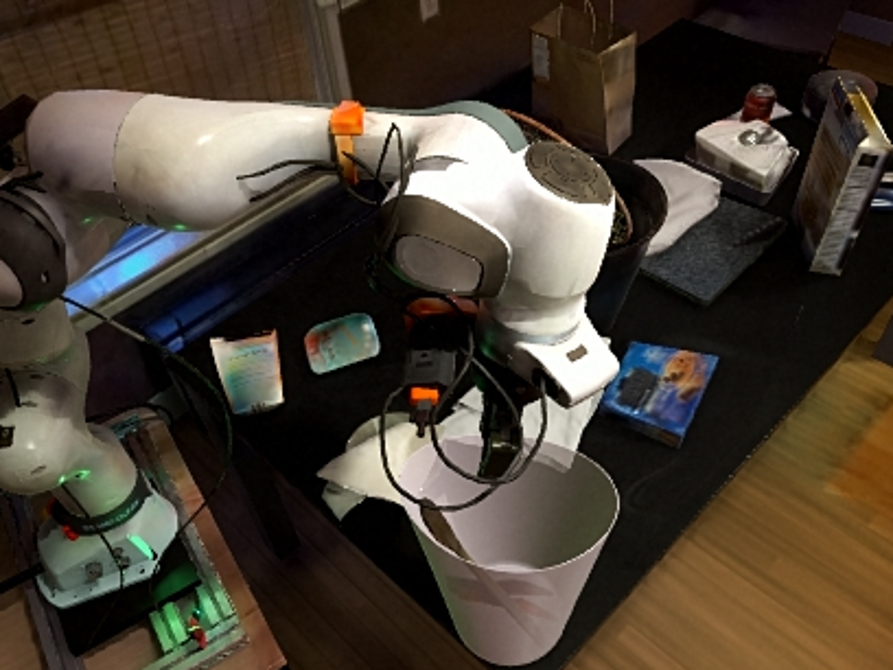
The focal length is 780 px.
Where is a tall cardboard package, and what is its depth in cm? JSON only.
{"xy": [841, 213], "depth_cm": 144.6}
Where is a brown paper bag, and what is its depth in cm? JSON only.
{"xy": [565, 49], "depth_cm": 169.2}
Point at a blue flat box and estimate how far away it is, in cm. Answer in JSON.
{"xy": [657, 377], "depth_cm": 137.4}
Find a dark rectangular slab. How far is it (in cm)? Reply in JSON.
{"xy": [683, 272], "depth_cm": 155.4}
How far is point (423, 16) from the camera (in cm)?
230.7
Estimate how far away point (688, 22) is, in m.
2.237
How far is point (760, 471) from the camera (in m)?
2.152
